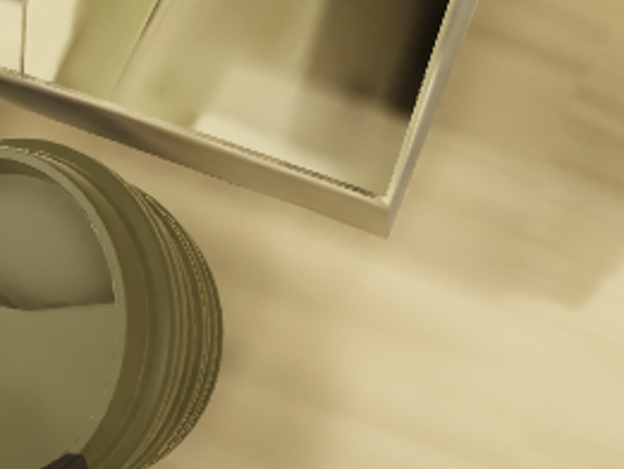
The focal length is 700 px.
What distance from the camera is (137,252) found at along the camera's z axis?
0.509ft

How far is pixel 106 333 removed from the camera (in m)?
0.14

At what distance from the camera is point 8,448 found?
5.62 inches

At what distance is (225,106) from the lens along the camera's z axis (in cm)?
21.8

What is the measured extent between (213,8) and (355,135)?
65 mm

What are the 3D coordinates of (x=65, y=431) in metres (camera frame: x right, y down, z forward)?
(-0.054, 0.042, 0.142)

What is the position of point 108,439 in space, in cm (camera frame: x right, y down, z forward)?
(-4.6, 4.5, 14.7)

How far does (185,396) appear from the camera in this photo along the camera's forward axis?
0.578 feet

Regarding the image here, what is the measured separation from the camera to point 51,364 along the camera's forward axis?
0.475 feet

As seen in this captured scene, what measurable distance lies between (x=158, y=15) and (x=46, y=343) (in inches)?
4.95

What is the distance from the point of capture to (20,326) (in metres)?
0.15

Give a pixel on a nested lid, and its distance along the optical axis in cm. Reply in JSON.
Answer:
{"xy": [22, 242], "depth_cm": 16.1}

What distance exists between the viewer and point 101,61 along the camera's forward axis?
0.684ft
